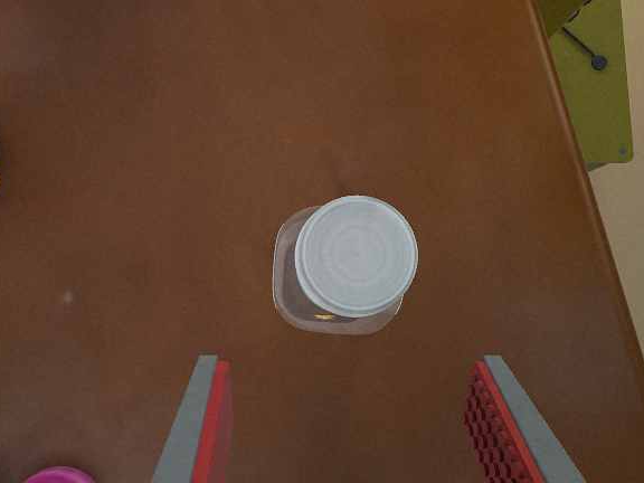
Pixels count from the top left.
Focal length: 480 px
Operator: For this image, determine the depth of pixel (x=580, y=115). Report lengths in m.
Robot: 0.896 metres.
Operator: For this image, determine the depth of pixel (x=509, y=371). Report lengths in m.
Robot: 0.121 metres.
Operator: For this image, determine the depth of pixel (x=356, y=202). Report lengths in m.
Robot: 0.156 metres.
Operator: For this image, determine the depth of pixel (x=397, y=272). Report lengths in m.
Robot: 0.154 metres.
Operator: For this image, determine the depth of pixel (x=538, y=437). Report lengths in m.
Robot: 0.104 metres.
